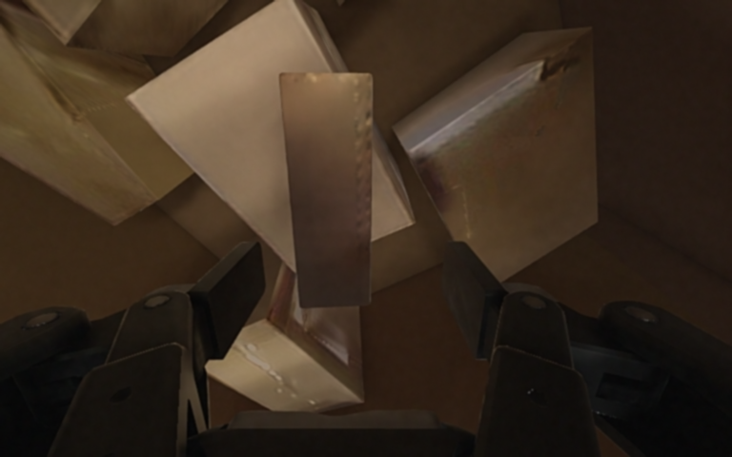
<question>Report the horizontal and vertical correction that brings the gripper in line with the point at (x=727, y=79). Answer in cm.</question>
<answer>26.9 right, 8.7 up</answer>
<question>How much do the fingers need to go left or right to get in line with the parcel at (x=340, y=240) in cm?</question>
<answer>1.0 left</answer>
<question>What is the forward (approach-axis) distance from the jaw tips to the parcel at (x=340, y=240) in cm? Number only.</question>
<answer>4.4</answer>
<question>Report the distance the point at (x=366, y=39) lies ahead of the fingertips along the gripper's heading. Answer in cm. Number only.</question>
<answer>26.3</answer>
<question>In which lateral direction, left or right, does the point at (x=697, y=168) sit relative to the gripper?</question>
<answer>right</answer>
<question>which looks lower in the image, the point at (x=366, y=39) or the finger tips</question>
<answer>the finger tips</answer>
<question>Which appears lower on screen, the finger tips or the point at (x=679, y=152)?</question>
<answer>the finger tips</answer>
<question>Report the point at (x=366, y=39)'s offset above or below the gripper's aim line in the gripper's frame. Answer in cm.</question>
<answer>15.2 up</answer>
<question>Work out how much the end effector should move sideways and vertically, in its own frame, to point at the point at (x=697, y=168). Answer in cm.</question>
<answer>31.4 right, 1.9 up</answer>
